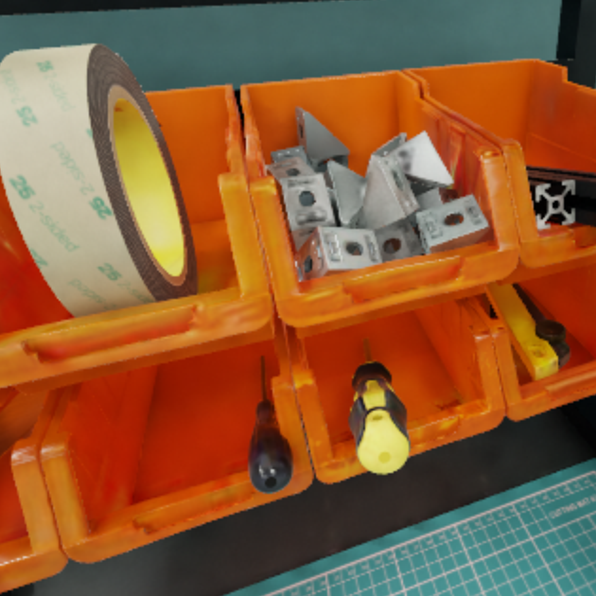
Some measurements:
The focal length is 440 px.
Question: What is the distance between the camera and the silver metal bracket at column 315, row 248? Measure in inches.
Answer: 7.3in

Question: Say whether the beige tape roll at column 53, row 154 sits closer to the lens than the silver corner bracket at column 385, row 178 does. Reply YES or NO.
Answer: YES

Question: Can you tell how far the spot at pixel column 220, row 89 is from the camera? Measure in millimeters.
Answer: 282mm

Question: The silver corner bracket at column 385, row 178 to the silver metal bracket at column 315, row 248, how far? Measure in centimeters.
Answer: 4.3cm

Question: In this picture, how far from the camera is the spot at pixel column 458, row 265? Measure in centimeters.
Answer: 17.6cm

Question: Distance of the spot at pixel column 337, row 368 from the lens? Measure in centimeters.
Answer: 32.7cm

